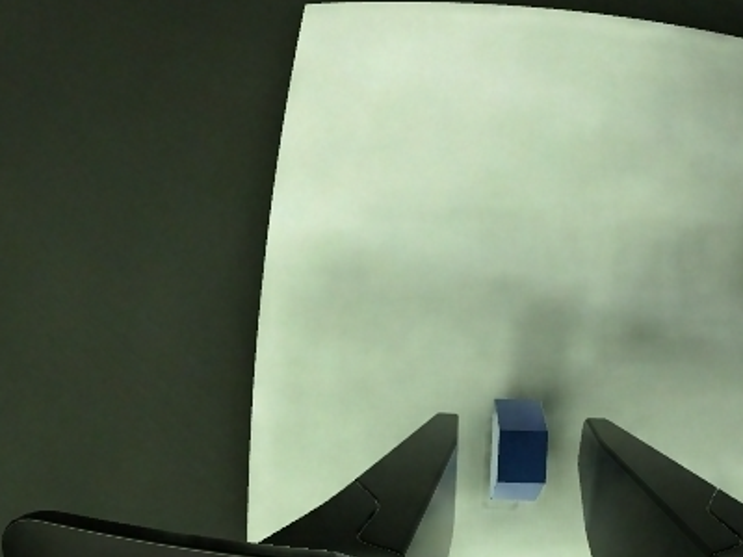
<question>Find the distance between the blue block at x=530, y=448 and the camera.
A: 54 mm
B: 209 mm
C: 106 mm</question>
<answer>C: 106 mm</answer>
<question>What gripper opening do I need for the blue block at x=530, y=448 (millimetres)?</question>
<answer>10 mm.</answer>
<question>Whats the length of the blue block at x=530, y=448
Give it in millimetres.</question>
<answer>20 mm.</answer>
